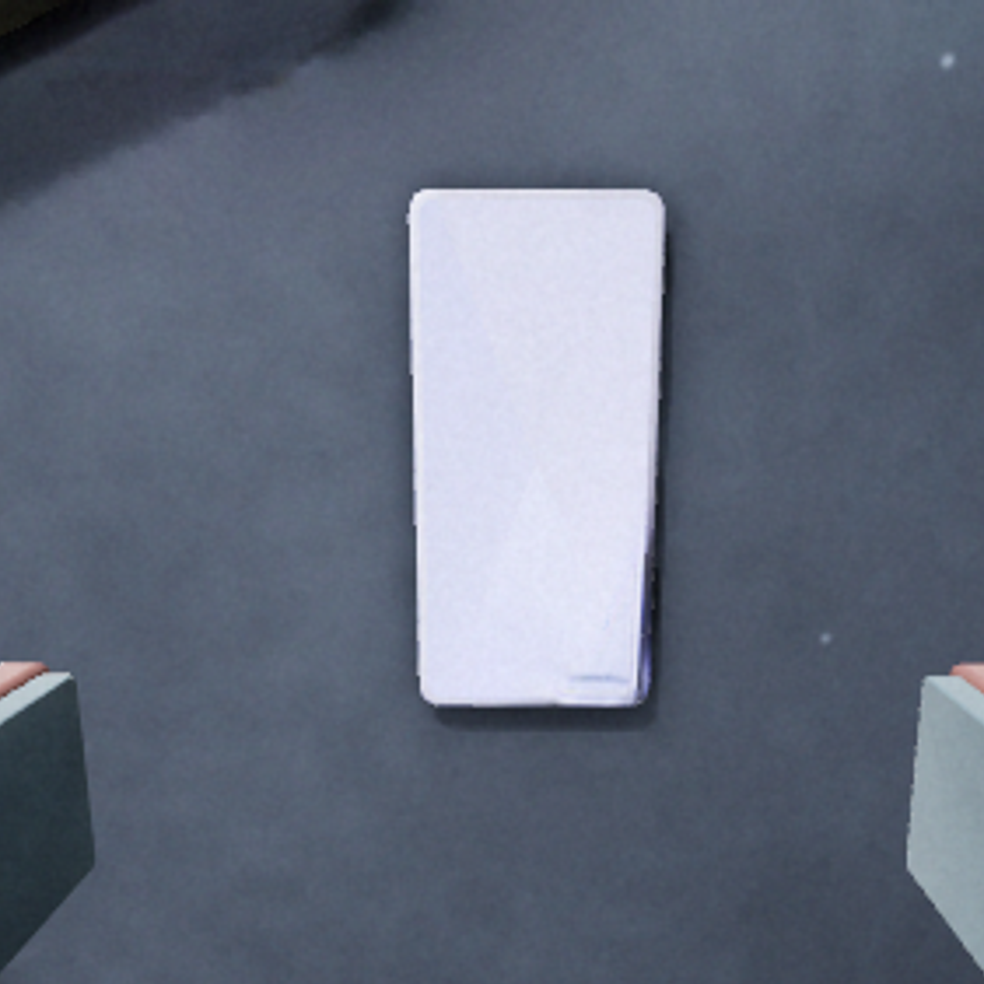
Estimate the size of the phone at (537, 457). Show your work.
Physical size ≈ 15.0 cm
Opposite edges: (537, 189), (537, 703)
Size in the image = 703 − 189 = 514 px
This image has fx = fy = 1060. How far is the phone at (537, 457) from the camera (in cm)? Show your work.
Depth = focal length × physical size / size in the image = 1060 × 15.0 / 514 = 30.9 cm
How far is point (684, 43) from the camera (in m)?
0.294
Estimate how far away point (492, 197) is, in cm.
29.6
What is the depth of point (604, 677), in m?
0.331
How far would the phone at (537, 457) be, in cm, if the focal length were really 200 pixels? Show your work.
Depth = focal length × physical size / size in the image = 200 × 15.0 / 514 = 5.8 cm
